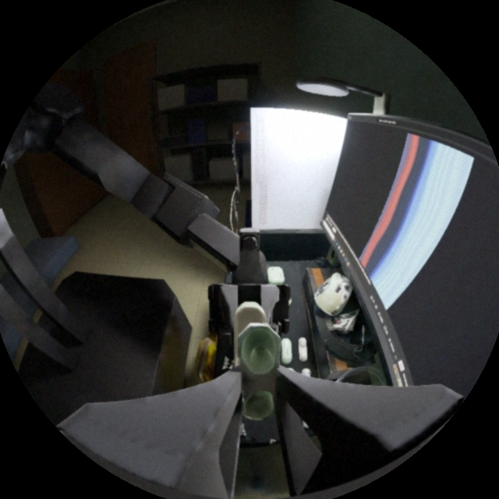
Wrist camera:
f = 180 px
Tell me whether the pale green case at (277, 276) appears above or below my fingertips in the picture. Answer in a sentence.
The pale green case at (277, 276) appears above the fingertips in the picture.
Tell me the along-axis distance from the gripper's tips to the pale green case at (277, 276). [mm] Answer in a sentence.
In the pointing direction, the distance still to close between the jaws and the pale green case at (277, 276) is 409 millimeters.
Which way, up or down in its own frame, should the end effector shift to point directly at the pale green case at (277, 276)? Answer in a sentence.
In the end effector's frame, pointing straight at the pale green case at (277, 276) requires the gripper to move up.
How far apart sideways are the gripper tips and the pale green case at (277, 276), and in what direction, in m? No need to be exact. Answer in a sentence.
Seen from the wrist camera, the pale green case at (277, 276) is offset from the fingertips by 0.07 meters right.
